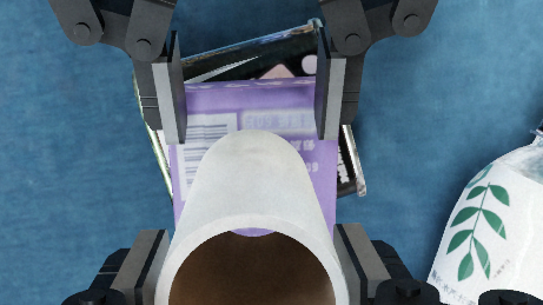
- Camera distance of point x=139, y=258?
A: 132 millimeters B: 268 millimeters
- A: 132 millimeters
- Is distance camera to point x=523, y=132 smaller than 800 millimeters?
A: Yes B: No
- A: Yes
- What depth would a depth sensor at the camera report for point x=385, y=73?
A: 322 millimeters B: 3366 millimeters C: 1539 millimeters D: 703 millimeters
- A: 322 millimeters
- How far do you reckon point x=397, y=46 is from point x=523, y=132?
A: 149 millimeters B: 90 millimeters C: 415 millimeters D: 249 millimeters
- B: 90 millimeters
- Is the camera closer to point x=397, y=46 than to point x=234, y=134?
A: Yes B: No
- B: No
